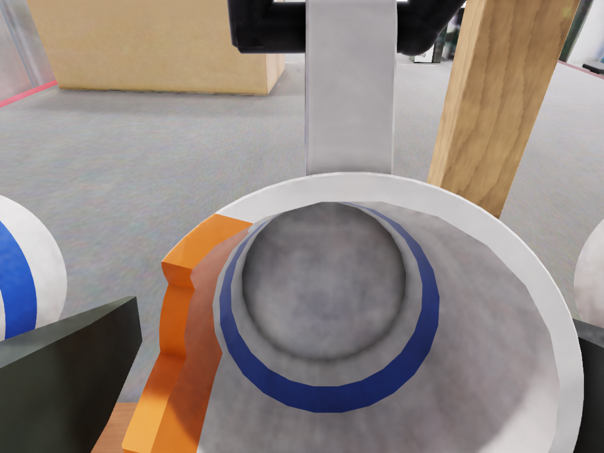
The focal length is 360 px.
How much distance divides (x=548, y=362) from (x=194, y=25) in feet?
2.731

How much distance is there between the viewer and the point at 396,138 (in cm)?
57.1

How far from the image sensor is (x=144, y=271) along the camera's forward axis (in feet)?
1.030

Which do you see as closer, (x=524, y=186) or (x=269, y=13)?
(x=269, y=13)

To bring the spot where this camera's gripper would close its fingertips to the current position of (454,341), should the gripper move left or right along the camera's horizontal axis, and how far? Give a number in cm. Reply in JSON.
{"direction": "right", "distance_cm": 2.6}

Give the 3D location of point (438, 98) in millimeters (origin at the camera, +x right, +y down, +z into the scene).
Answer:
(290, -271, 759)

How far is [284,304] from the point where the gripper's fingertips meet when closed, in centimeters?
2.4

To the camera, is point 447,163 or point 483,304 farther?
point 447,163

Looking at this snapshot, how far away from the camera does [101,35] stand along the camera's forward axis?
75.3cm

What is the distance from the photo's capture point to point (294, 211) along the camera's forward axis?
0.300 ft

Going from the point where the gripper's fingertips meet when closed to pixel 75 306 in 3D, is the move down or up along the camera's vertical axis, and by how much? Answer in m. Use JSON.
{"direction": "down", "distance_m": 0.043}

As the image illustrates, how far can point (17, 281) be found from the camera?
79 mm

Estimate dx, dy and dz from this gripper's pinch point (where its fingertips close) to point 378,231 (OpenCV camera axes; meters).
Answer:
(0.017, -0.019, 0.021)

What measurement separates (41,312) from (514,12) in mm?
133

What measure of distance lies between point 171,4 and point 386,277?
31.77 inches

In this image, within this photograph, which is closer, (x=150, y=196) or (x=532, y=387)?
(x=532, y=387)

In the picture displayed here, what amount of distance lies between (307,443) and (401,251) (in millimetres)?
48

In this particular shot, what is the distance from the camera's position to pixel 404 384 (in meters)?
0.076

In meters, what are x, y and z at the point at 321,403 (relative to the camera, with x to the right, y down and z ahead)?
(0.004, 0.040, 0.080)

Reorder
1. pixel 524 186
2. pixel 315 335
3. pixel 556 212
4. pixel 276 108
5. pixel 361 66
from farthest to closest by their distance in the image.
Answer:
pixel 276 108
pixel 524 186
pixel 556 212
pixel 315 335
pixel 361 66

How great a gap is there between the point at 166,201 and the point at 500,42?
385mm

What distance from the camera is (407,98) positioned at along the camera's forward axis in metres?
0.760

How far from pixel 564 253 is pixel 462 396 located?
347 millimetres

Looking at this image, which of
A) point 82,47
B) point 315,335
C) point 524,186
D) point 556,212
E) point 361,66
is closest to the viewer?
point 361,66

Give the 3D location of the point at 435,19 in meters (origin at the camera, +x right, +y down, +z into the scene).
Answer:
(0.016, -0.026, 0.044)

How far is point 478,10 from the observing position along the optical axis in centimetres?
8.6

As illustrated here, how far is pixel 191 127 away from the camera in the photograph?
618mm
